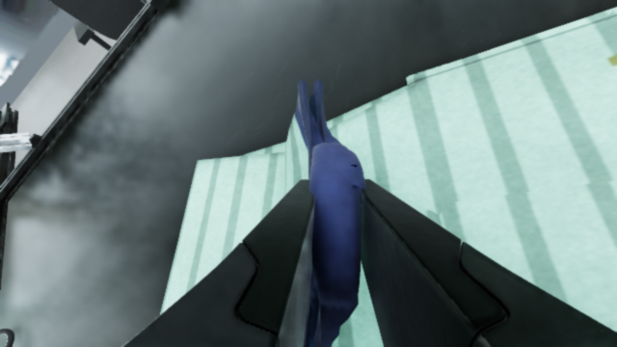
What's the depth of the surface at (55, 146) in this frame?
17 inches

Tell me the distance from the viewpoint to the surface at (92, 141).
14 inches

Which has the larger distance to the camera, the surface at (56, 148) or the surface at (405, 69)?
the surface at (56, 148)

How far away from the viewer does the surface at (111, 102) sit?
15 inches

